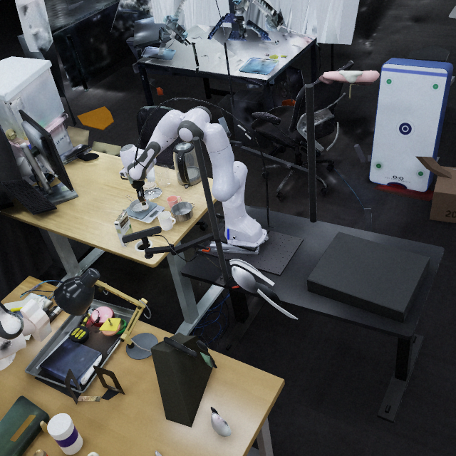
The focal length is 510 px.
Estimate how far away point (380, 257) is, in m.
2.385
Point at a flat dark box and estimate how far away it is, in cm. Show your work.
Pixel: (375, 275)
Edge pixels: (320, 258), (418, 291)
Size in the image = sqrt((418 - 320)**2 + (291 - 258)**2) = 103 px
Real size ~ 45.4 cm
Distance from the camera = focal length * real size / size in the image = 510 * 45.4 / 103 = 224.8 cm
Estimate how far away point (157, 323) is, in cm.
327.2
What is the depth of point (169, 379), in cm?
198.8
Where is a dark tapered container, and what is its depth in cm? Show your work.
Pixel: (187, 378)
Edge pixels: (178, 332), (196, 413)
Size in the image = sqrt((196 - 178)**2 + (413 - 332)**2) = 83 px
Real size ~ 32.3 cm
Distance from the camera = focal length * real size / size in the image = 510 * 32.3 / 83 = 198.5 cm
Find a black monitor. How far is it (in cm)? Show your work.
Pixel: (40, 144)
Edge pixels: (19, 109), (61, 203)
Size in the image = sqrt((61 - 19)**2 + (203 - 109)**2) = 103 px
Real size ~ 61.2 cm
Distance from the camera = focal length * real size / size in the image = 510 * 61.2 / 103 = 303.0 cm
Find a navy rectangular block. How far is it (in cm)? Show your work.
Pixel: (57, 361)
Edge pixels: (57, 378), (83, 344)
Size in the image = sqrt((83 - 57)**2 + (378 - 344)**2) = 43 px
Real size ~ 18.0 cm
Distance from the camera = focal length * real size / size in the image = 510 * 18.0 / 43 = 213.5 cm
